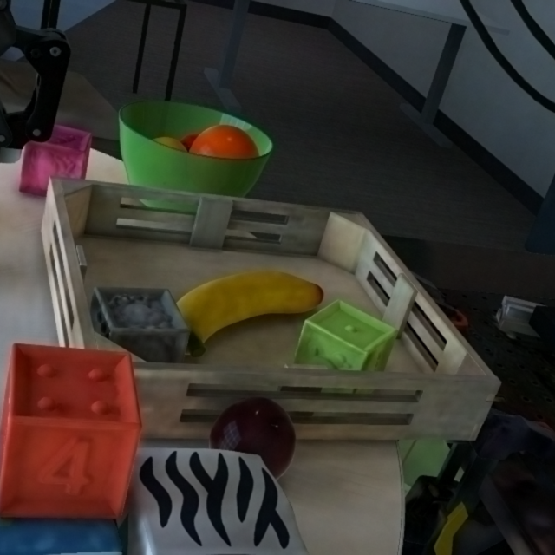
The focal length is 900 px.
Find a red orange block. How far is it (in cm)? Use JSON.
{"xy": [78, 449], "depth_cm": 37.7}
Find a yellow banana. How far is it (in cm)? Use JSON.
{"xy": [261, 295], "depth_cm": 72.2}
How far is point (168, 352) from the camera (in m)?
0.608
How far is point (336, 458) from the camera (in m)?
0.619
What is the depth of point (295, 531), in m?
0.424
